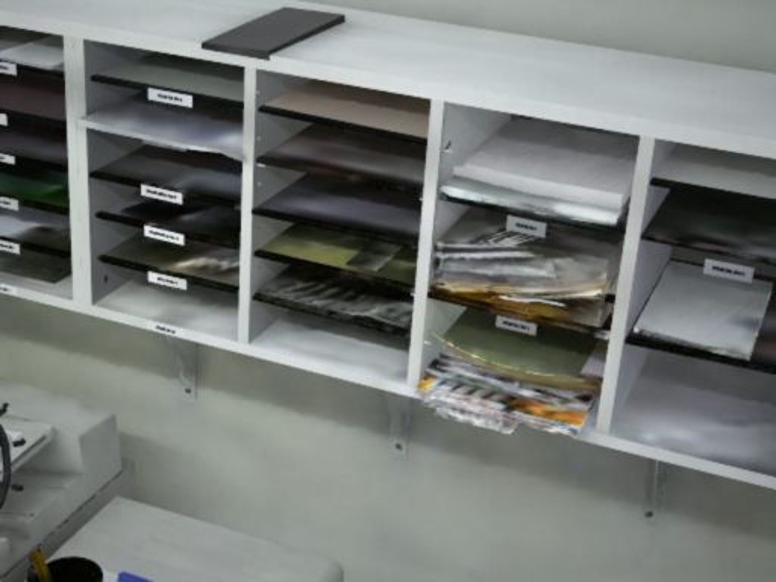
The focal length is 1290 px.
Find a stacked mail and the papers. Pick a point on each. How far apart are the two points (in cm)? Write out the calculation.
Stacked mail: at (560, 293), depth ≈ 150.8 cm
Papers: at (456, 187), depth ≈ 154.7 cm
Difference in the image plane ≈ 17.4 cm
Depth difference = 154.7 − 150.8 = 3.9 cm
Straight-line distance = √(difference in the image plane² + depth difference²) = √(17.4² + 3.9²) = 17.8 cm
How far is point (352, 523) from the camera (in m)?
2.172
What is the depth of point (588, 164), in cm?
159.9
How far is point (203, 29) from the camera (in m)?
1.657
